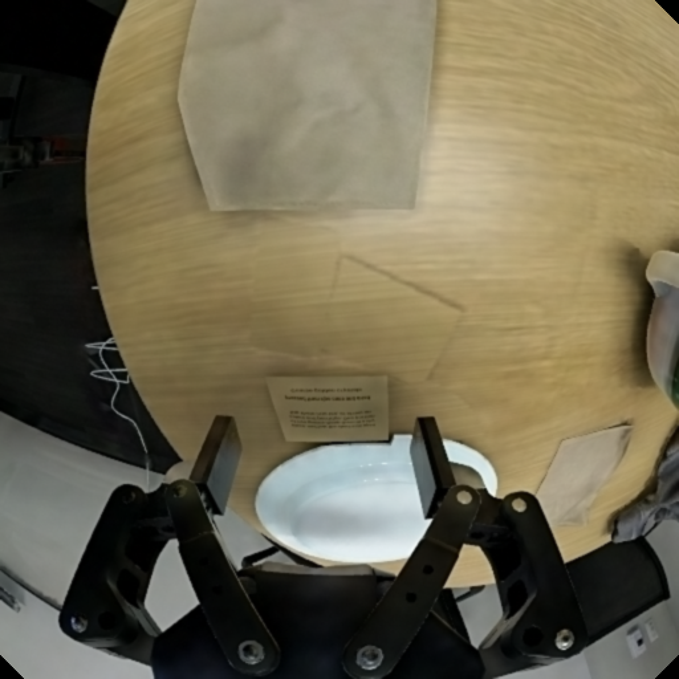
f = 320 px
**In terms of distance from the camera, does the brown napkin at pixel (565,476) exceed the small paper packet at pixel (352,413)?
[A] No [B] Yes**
[B]

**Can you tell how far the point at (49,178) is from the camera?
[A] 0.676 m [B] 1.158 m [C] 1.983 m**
[A]

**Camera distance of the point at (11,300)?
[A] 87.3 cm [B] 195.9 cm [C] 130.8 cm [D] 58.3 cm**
[A]

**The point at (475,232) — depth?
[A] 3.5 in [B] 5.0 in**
[B]

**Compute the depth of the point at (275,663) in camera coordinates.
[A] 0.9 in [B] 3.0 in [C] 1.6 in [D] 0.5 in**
[C]

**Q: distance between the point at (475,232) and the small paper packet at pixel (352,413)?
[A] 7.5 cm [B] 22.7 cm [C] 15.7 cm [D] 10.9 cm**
[D]

